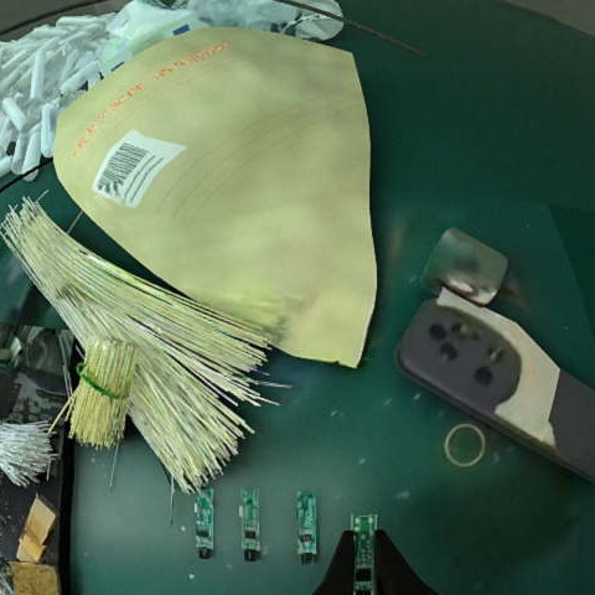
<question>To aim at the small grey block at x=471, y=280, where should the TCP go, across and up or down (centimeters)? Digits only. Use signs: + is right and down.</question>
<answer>(+5.8, -8.0)</answer>
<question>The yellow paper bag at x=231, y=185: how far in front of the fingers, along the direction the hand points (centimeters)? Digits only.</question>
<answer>9.9</answer>
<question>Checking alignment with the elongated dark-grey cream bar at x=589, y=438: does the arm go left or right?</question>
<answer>right</answer>
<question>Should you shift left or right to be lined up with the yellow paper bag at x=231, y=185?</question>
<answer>left</answer>
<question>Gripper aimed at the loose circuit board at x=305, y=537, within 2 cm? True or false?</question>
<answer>false</answer>
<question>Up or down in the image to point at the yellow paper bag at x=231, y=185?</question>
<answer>up</answer>
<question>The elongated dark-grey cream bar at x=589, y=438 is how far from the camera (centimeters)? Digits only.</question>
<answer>14.7</answer>
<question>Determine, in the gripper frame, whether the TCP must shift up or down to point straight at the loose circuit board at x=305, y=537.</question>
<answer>down</answer>
